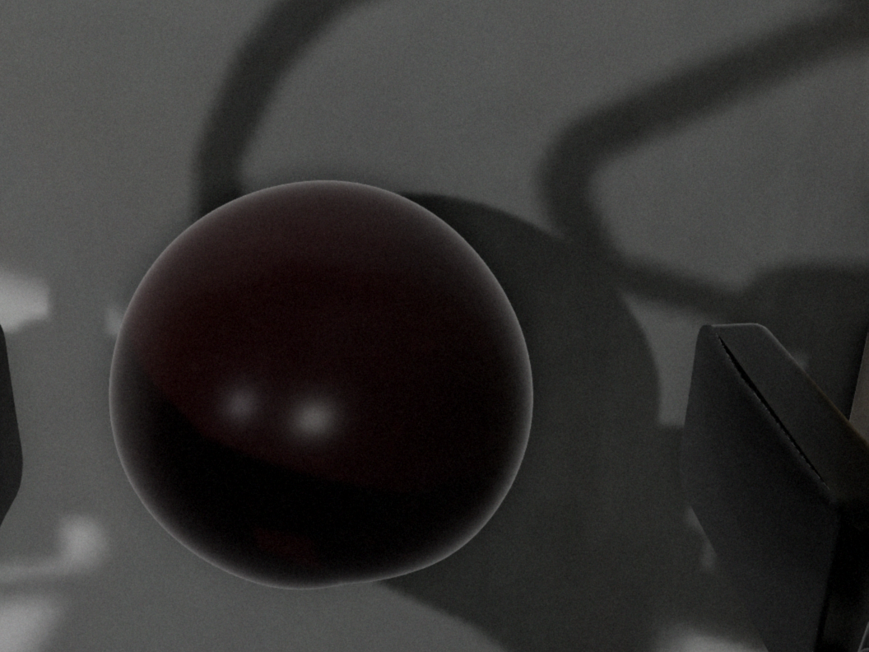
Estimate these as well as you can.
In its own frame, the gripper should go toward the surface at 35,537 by 5.3 centimetres to the left and 5.1 centimetres down.
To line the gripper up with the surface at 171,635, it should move 3.1 centimetres to the left and 7.1 centimetres down.
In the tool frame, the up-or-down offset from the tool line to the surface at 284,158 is 1.5 centimetres up.
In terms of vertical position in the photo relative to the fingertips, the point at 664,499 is further down.
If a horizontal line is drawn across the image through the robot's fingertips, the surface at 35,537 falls below it.
